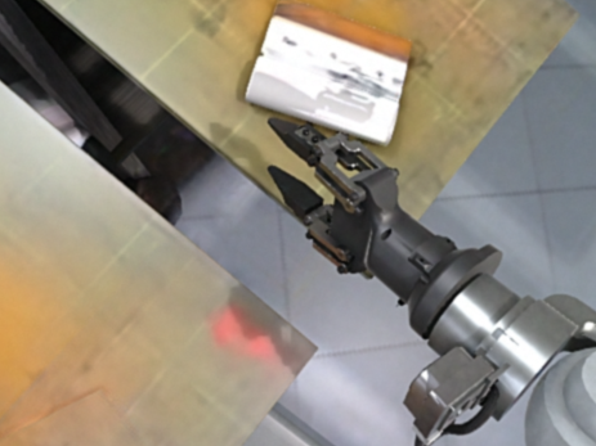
viewer distance to the rectangular block located at [307, 75]: 52 cm.
the point at [71, 225]-the point at [337, 178] closer to camera: The point at [337, 178].
larger camera distance the point at [386, 355] or the point at [376, 135]: The point at [386, 355].
viewer distance to the point at [236, 270]: 141 cm.
camera range to the point at [269, 359]: 49 cm.
d(the rectangular block located at [307, 75], the point at [71, 225]): 27 cm.
the point at [211, 270] distance from viewpoint: 50 cm.
